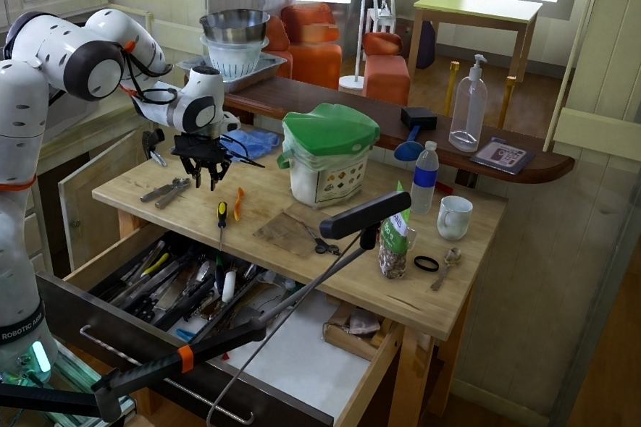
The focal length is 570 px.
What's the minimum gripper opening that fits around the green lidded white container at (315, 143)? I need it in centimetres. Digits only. 26
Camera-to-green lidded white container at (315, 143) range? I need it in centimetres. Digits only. 151
